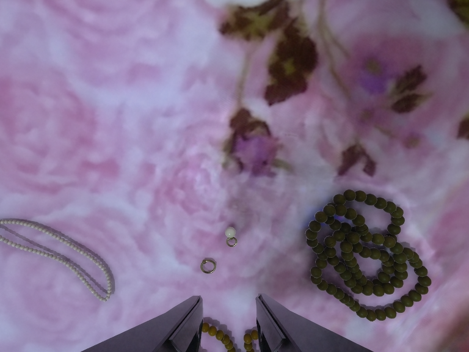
(1) Distance from the jaw tips to the white pearl necklace seen at (91, 258) along the approach axis? Use a full sentence.
Solution: The gripper's remaining advance to be level with the white pearl necklace seen at (91, 258) is 68mm.
(2) Looking at the wrist feed, should the fingers be moved up or down to point at the brown bead necklace seen at (221, 337)? Use a full sentence.
Solution: As shown by the wrist cam, the gripper reaches the brown bead necklace seen at (221, 337) in aim by moving down.
(3) How far left or right should I steer the arm to line up with the spot at (203, 322)? Use a full sentence.
Solution: Compared with the fingertips, the spot at (203, 322) sits off to the side by 24mm to the left.
